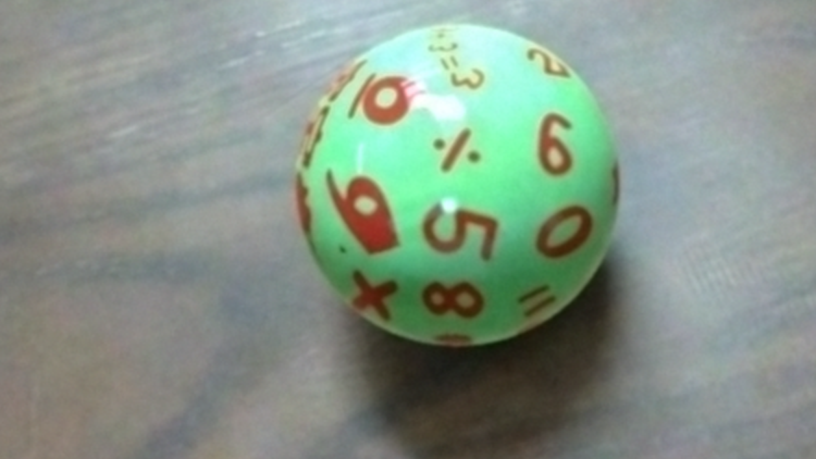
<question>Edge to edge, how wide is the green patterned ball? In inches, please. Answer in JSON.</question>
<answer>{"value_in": 2.4}</answer>
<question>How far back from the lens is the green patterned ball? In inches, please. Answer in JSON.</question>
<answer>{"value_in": 5.9}</answer>
